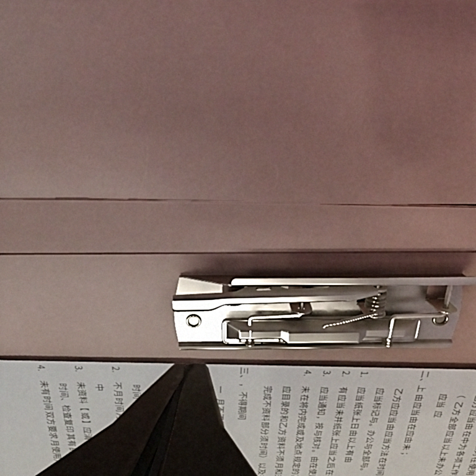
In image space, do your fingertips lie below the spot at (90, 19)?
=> yep
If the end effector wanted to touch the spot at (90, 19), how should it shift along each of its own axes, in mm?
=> 28 millimeters to the left, 84 millimeters up and 42 millimeters forward
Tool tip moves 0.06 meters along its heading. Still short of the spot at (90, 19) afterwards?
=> nope
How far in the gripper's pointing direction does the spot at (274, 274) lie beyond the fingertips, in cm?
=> around 4.6 centimeters
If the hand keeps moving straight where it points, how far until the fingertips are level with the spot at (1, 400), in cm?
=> around 4.4 centimeters
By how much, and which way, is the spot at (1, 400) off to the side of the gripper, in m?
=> 0.078 meters to the left
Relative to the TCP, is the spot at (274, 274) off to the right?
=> yep
